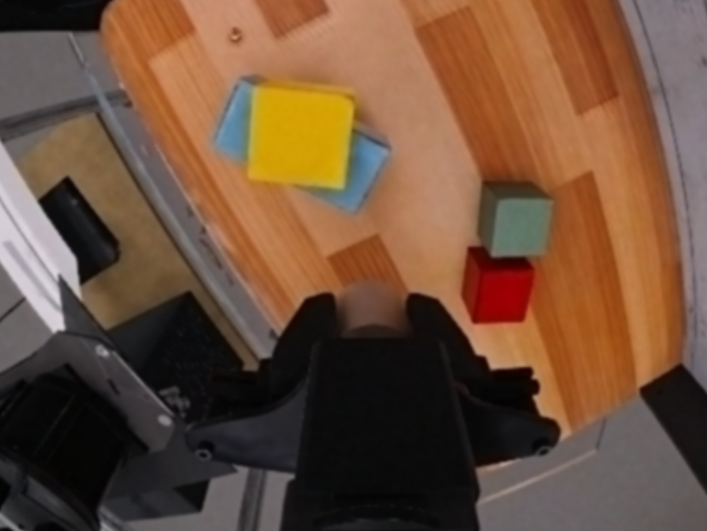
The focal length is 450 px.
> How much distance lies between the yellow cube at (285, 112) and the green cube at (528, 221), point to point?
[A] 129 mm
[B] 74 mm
[A]
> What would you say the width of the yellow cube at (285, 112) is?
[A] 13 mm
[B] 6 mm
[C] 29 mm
[C]
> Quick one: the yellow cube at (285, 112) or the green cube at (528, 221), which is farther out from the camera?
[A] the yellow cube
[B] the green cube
[B]
